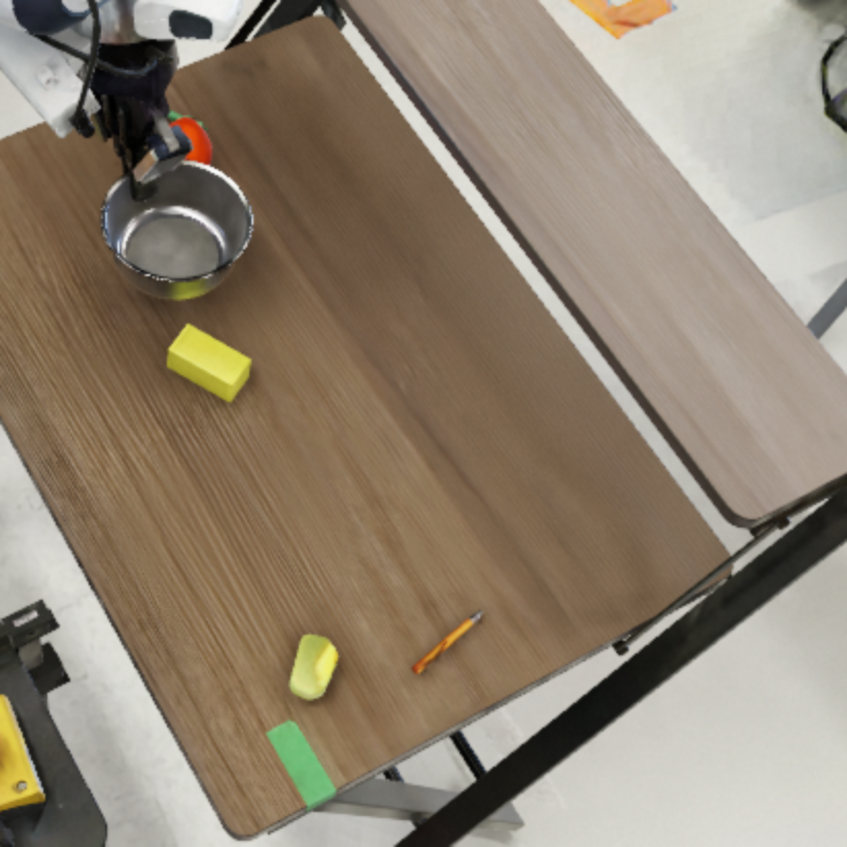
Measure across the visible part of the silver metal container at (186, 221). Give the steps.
Physical size ≈ 11.6 cm
Opposite edges: (109, 247), (251, 213)
Size in pixels = √((251 − 109)² + (247 − 213)²) = 146 px
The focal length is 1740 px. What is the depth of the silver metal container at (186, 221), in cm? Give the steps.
Distance from the camera = focal length × physical size / size in pixels = 1740 × 11.6 / 146 = 138.2 cm
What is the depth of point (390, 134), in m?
1.535
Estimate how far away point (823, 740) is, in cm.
201.4
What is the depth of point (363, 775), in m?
1.244
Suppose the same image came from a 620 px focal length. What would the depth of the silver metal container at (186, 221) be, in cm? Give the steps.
Distance from the camera = focal length × physical size / size in pixels = 620 × 11.6 / 146 = 49.3 cm
